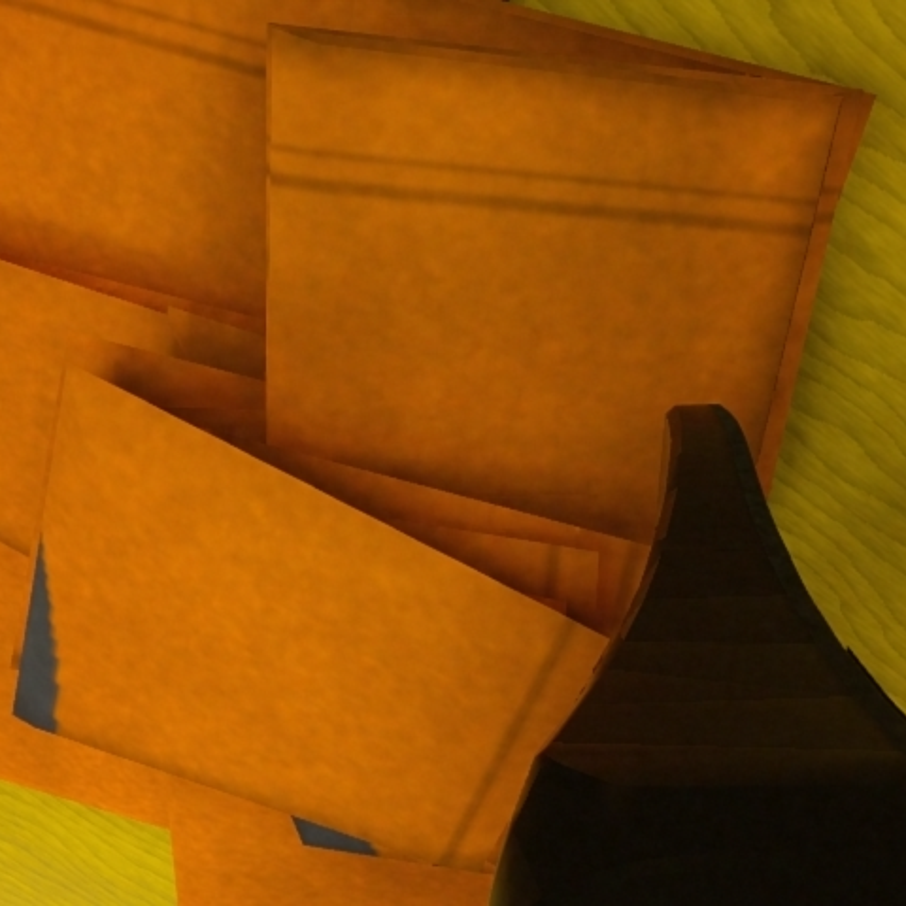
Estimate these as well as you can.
How far does the hand have to reach forward to get level with the spot at pixel (708, 193) in cm? Roughly is fine.
=> 4
How far away along the pointing direction is the spot at pixel (703, 212) from the gripper fingertips in cm? Roughly is fine.
=> 4
Where's the spot at pixel (703, 212) relative to the claw, left or right?
=> left
